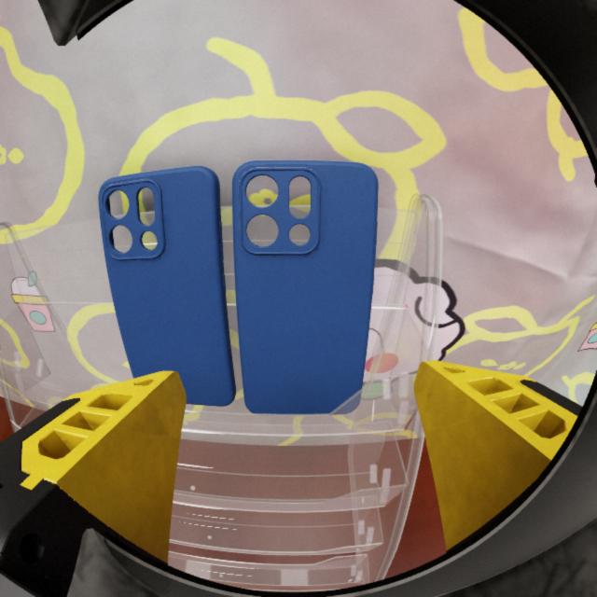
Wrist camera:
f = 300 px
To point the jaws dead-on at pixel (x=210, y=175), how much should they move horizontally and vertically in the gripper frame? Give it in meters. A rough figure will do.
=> It's 0.04 m left and 0.06 m up.
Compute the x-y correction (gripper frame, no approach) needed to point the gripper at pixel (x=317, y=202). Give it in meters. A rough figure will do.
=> Go 0.01 m right and 0.04 m up.
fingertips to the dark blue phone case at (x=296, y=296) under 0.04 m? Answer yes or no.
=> no
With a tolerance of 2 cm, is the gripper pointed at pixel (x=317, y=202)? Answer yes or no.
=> no
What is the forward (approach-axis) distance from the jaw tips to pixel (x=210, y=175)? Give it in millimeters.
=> Pixel (x=210, y=175): 78 mm.
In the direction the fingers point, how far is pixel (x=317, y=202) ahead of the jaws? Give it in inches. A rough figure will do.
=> 3 in forward.
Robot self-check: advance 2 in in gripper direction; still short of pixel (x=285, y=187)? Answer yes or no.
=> yes
